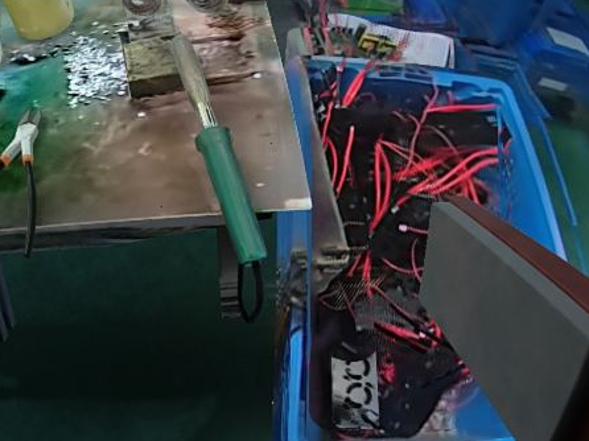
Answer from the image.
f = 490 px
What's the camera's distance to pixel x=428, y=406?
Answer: Roughly 68.2 cm.
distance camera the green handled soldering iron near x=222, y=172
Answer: Roughly 36.9 cm.
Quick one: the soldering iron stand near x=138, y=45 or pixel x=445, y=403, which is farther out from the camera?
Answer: Pixel x=445, y=403.
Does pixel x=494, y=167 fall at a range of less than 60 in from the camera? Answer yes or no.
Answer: Yes.
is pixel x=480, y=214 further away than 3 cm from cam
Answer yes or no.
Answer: Yes.
